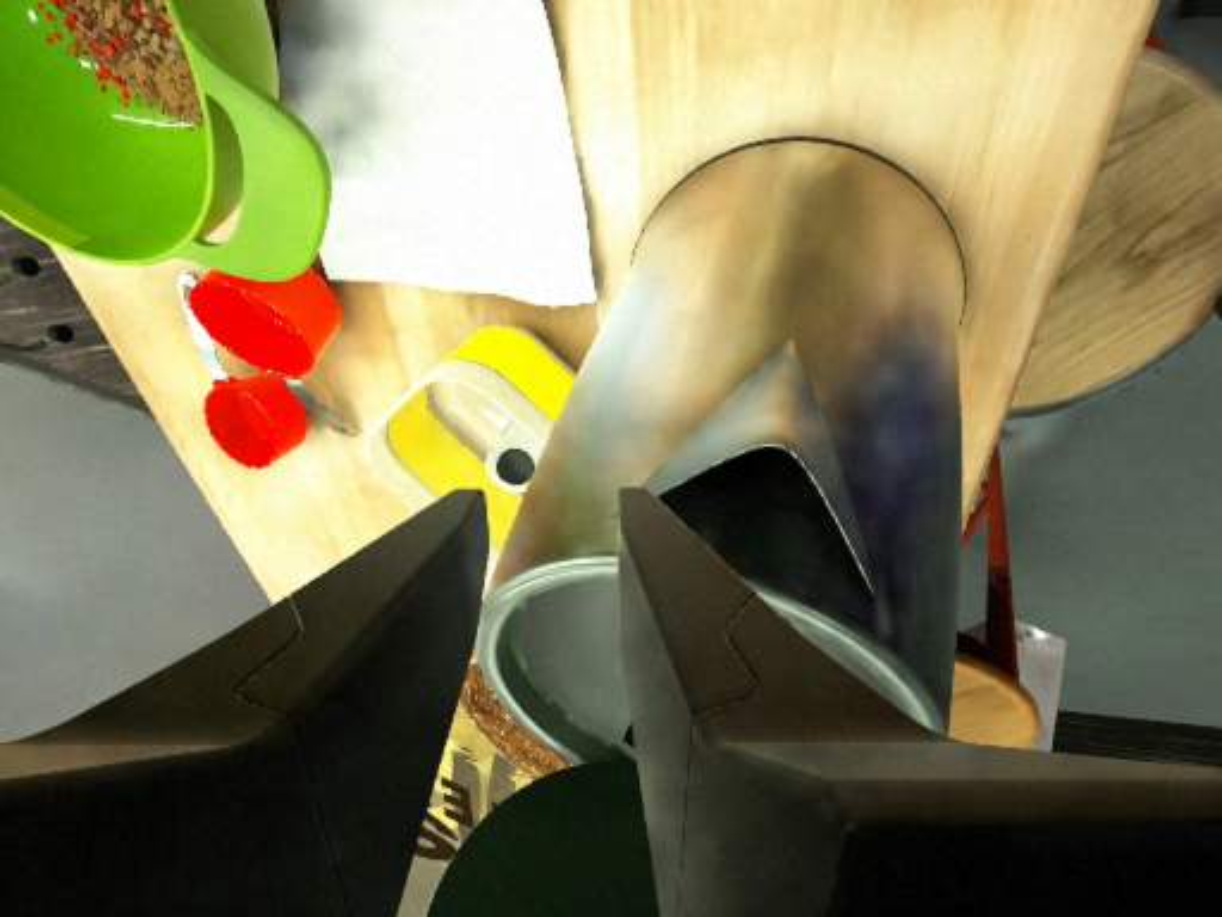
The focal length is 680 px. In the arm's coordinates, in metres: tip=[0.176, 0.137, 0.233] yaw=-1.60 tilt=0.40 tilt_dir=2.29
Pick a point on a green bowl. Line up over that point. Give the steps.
Green bowl: pixel (70, 165)
Where the gripper would land: (769, 91)
Gap right in the image ≈ -0.334 m
Gap up in the image ≈ -0.048 m
Image right, in the arm's axes = (cos(yaw), sin(yaw)) = (cos(-1.60), sin(-1.60)) = (-0.029, -1.000)
Image up, in the arm's axes = (-sin(yaw), cos(yaw)) = (1.000, -0.029)
Move = gap right × image right + gap up × image up = -0.334 × (-0.029, -1.000) + (-0.048) × (1.000, -0.029) = (-0.038, 0.335) m
New position = tip + move = (0.176, 0.137) + (-0.038, 0.335) = (0.138, 0.472) m
Length of the move = √((-0.038)² + 0.335²) = 0.337 m
Lined up before the move (within 0.02 m)? 0.337 ≥ 0.02, so no
